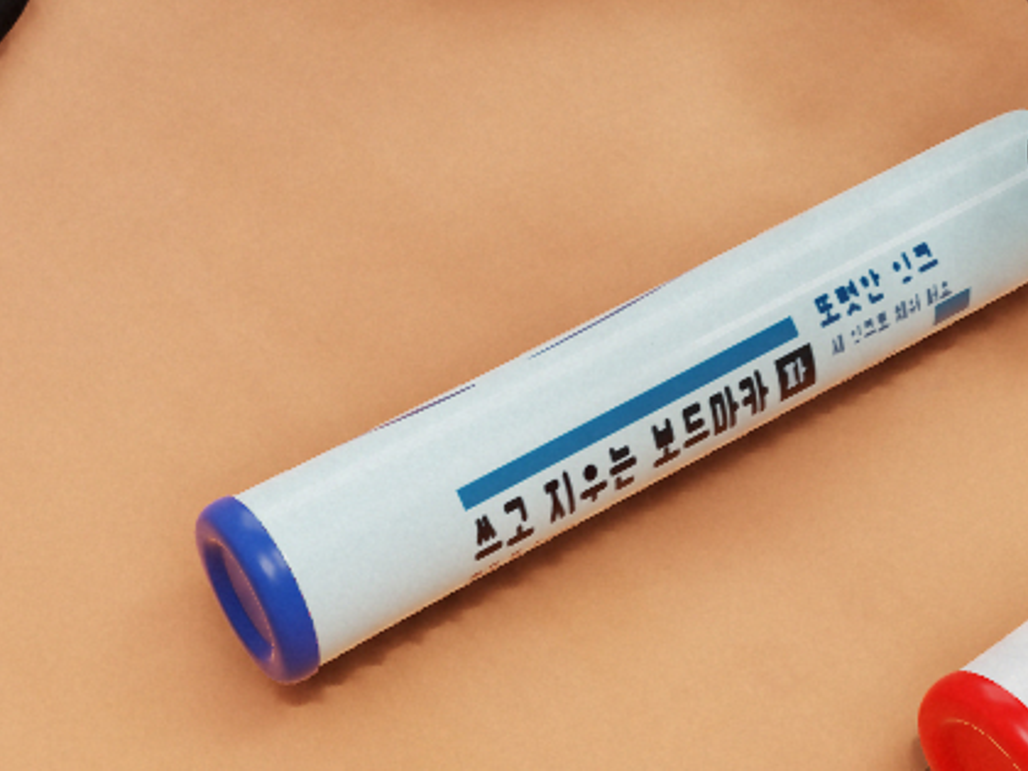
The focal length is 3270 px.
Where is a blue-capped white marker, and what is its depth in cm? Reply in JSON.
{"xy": [527, 461], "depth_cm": 30.9}
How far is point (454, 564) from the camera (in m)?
0.31
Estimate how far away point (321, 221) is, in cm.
34.9
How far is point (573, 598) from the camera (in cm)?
31.8
